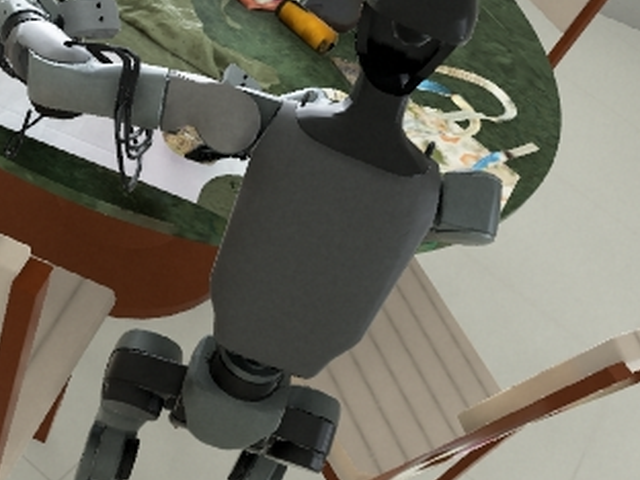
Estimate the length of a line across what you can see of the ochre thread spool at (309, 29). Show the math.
Real size ≈ 12.7 cm
Opposite edges: (279, 3), (333, 49)
Apparent size = sqrt((333 - 279)^2 + (49 - 3)^2) = 71 px
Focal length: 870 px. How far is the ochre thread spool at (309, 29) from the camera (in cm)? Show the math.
Depth = focal length * real size / apparent size = 870 * 12.7 / 71 = 155.6 cm
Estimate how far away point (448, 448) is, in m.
1.248
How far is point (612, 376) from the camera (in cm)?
102.8
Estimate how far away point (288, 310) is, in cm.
97.9
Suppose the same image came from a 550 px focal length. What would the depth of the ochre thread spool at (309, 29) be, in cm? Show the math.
Depth = focal length * real size / apparent size = 550 * 12.7 / 71 = 98.4 cm
